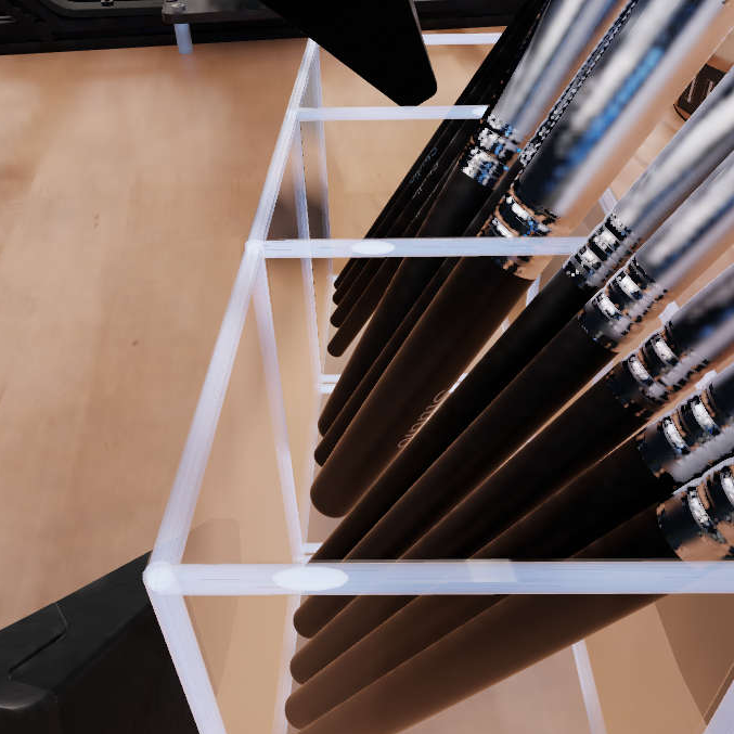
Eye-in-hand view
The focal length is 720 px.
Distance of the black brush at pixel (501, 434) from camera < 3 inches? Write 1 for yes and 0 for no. 0
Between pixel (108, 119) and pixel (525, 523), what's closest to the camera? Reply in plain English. Pretty sure it's pixel (525, 523).
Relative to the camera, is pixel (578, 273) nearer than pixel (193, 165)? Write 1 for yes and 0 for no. 1
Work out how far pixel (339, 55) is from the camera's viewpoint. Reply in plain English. About 7.5 inches from the camera.
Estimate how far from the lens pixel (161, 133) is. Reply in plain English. I'd estimate 15.0 inches.
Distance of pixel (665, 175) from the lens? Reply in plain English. Pixel (665, 175) sits about 3.6 inches away.
